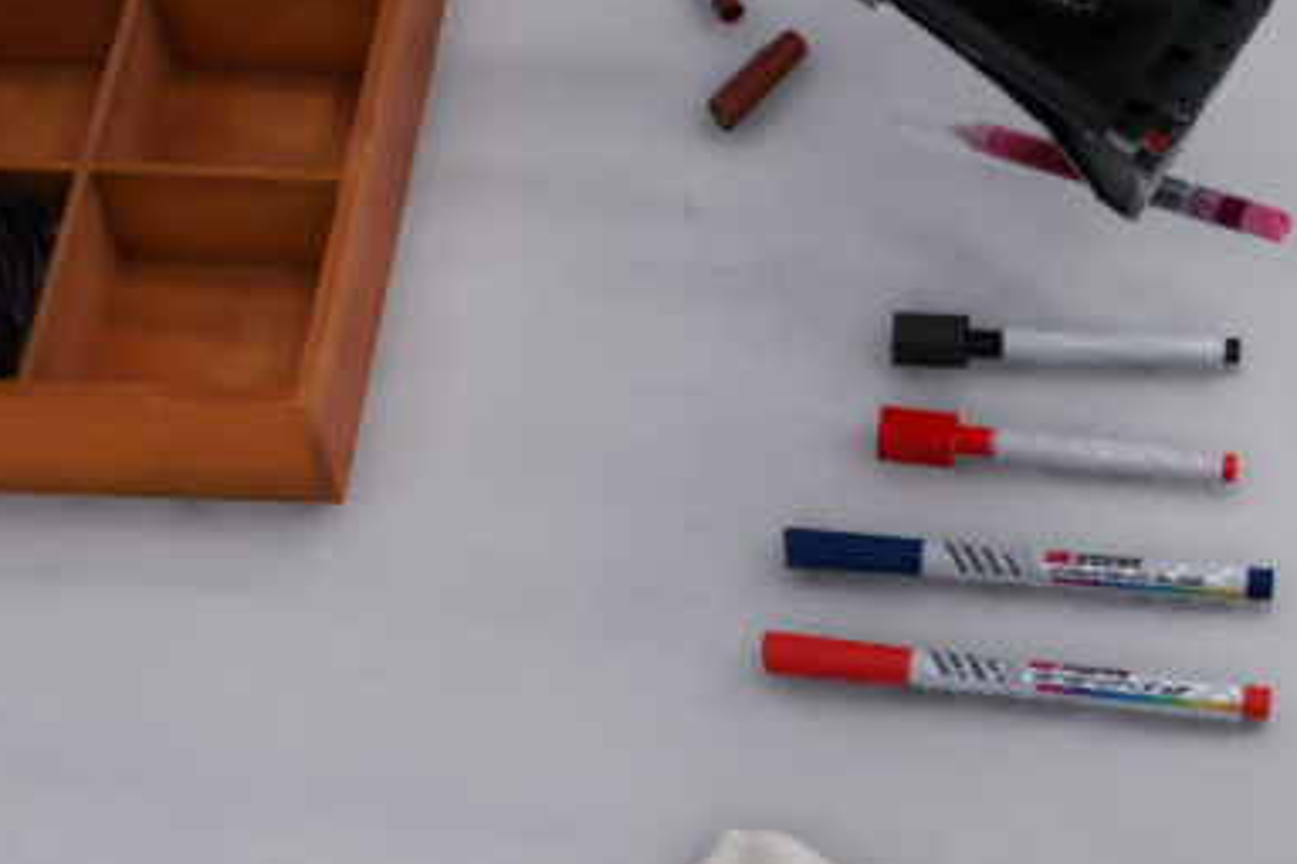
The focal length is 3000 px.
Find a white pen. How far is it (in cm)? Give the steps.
Location: (1224, 584)
Edges: (921, 556), (1272, 585)
Size in the image = sqrt((1272 - 921)^2 + (585 - 556)^2) = 352 px
True size ≈ 10.0 cm
Distance from the camera = focal length * true size / size in the image = 3000 * 10.0 / 352 = 85.2 cm
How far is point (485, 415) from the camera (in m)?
0.919
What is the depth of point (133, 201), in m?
0.931
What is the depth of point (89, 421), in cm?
87.7
